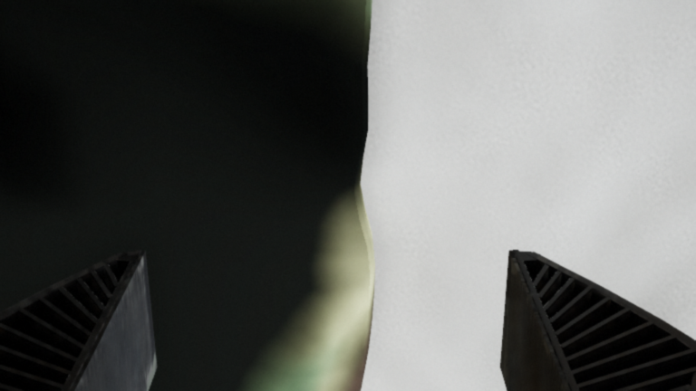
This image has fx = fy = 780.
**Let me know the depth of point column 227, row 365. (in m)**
Roughly 0.192 m.

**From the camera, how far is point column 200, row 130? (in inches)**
The camera is 6.6 in from point column 200, row 130.

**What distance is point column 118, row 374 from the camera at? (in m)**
Its depth is about 0.126 m.

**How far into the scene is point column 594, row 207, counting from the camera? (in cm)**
Roughly 18.8 cm from the viewpoint.

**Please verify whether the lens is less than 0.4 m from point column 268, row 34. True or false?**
True.

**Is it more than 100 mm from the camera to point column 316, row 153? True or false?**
True.

